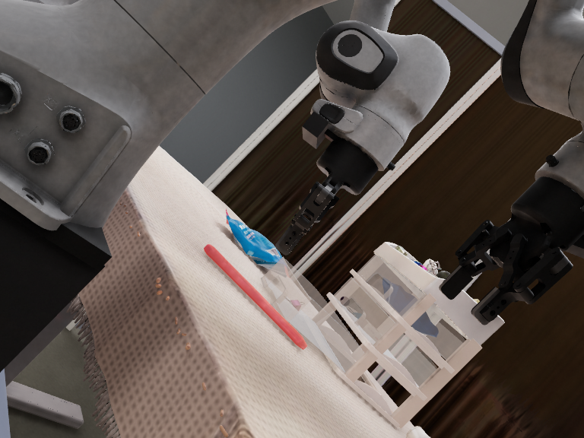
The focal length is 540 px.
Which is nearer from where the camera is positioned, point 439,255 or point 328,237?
point 439,255

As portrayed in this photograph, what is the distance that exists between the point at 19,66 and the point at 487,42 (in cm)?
176.0

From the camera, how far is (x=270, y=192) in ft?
6.152

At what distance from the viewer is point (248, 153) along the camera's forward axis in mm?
1891

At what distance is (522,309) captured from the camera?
1378mm

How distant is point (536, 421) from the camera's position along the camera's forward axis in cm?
129.2

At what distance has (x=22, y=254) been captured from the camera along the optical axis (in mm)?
380

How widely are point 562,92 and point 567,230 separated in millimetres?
142

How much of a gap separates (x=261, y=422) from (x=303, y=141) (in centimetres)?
152.7

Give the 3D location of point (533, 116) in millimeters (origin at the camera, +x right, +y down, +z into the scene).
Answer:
(728, -309, 1622)

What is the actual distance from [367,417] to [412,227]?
0.976 metres

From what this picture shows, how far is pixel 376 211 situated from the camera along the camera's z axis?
1.780 meters

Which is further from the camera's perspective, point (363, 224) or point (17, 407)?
point (363, 224)

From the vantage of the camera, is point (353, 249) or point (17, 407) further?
point (353, 249)

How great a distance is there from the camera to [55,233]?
368 mm

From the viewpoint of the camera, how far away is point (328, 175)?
2.362 feet

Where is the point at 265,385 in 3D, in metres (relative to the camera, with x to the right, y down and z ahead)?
(-0.024, 0.151, 0.486)
